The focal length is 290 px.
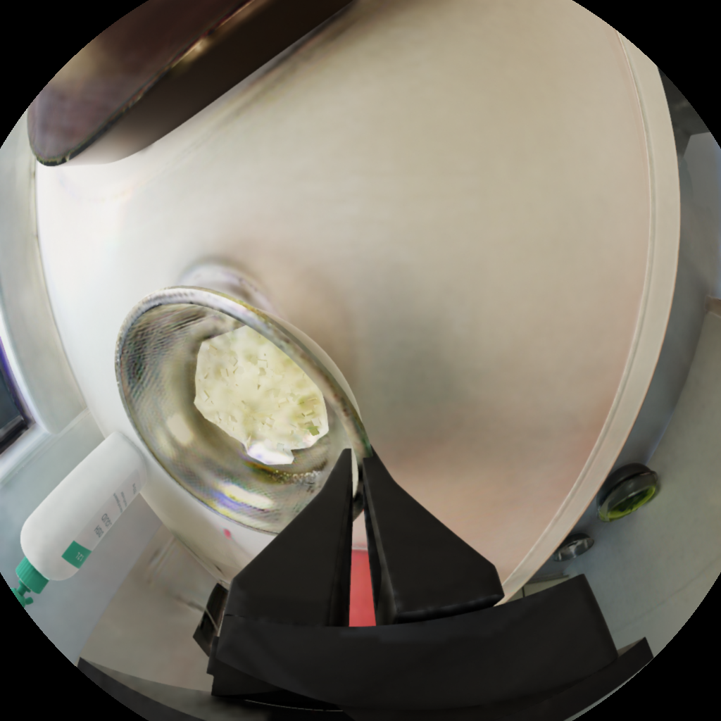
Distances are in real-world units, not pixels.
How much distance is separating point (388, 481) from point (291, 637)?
5.1 centimetres

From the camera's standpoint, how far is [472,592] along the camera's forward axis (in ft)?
0.111

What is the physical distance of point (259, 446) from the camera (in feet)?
0.466

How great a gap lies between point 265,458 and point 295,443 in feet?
0.064

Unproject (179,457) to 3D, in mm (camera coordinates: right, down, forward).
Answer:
(-108, 58, 142)

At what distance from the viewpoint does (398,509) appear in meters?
0.061

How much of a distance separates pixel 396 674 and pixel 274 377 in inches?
4.52

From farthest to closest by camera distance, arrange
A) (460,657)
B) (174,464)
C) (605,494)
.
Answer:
(605,494) > (174,464) > (460,657)

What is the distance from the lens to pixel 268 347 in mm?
119

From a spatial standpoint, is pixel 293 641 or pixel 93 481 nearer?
pixel 293 641

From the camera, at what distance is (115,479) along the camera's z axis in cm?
22.4

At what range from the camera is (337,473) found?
0.087 m

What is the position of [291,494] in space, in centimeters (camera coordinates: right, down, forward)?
(-4.1, 8.0, 15.5)

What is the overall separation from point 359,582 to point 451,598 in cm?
23.5

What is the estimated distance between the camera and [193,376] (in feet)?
0.472

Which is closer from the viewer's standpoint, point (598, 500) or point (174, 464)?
point (174, 464)

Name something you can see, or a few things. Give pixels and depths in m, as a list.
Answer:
- white pump bottle [82,527]: 0.162 m

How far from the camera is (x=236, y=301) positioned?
0.078m
